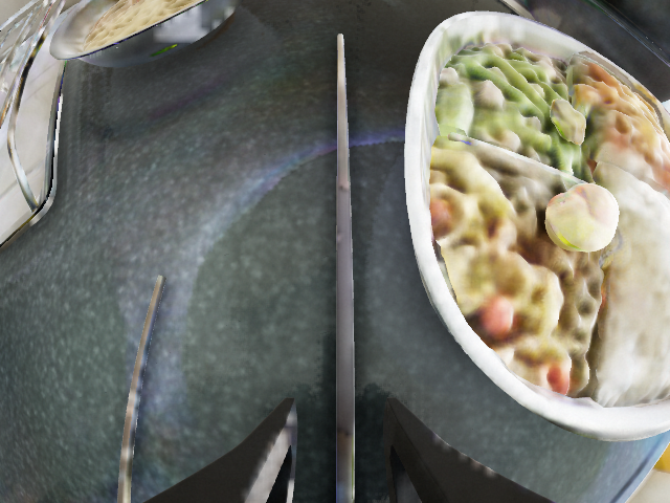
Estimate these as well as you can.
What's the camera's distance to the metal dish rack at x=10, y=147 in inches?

3.6

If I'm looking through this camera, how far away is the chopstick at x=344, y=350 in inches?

4.2

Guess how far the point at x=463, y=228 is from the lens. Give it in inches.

3.5

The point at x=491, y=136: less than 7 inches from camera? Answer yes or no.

Yes.

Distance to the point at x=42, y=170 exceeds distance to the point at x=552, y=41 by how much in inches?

1.1

